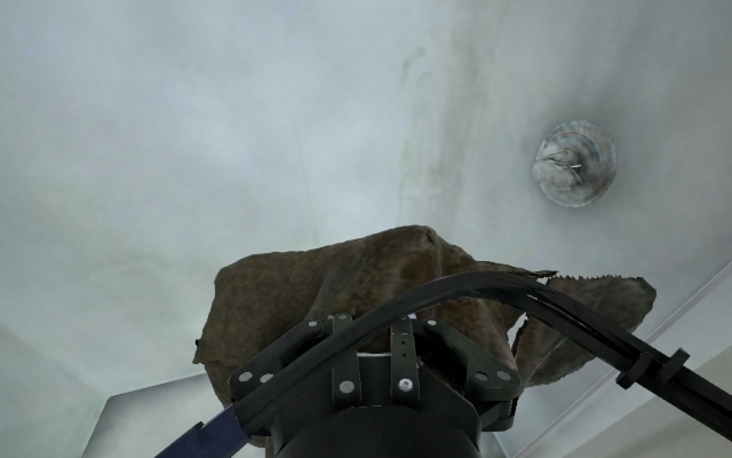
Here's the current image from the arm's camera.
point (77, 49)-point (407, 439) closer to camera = Point (407, 439).
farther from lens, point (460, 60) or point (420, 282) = Point (460, 60).
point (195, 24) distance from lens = 559 millimetres.
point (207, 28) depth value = 567 millimetres.
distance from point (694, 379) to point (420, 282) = 164 millimetres.
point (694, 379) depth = 61 millimetres.
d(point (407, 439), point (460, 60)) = 868 millimetres.
